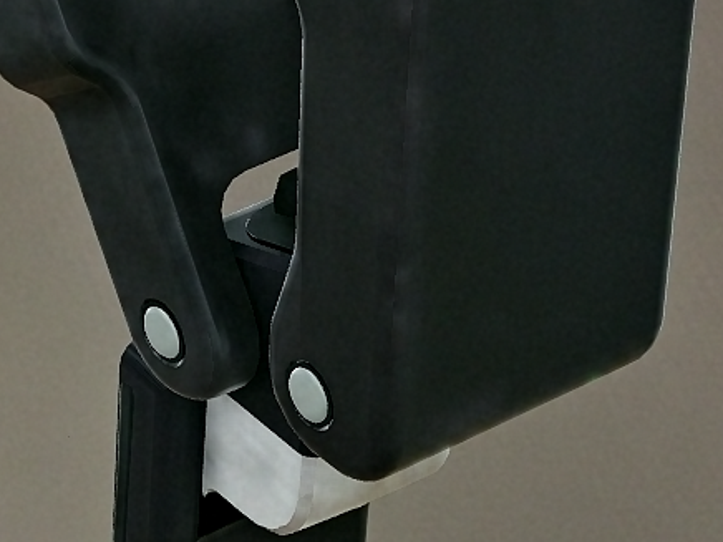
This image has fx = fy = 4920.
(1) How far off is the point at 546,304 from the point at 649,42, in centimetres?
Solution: About 2.1 centimetres.
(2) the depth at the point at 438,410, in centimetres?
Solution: About 34.6 centimetres.
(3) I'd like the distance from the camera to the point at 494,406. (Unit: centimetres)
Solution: About 35.0 centimetres.
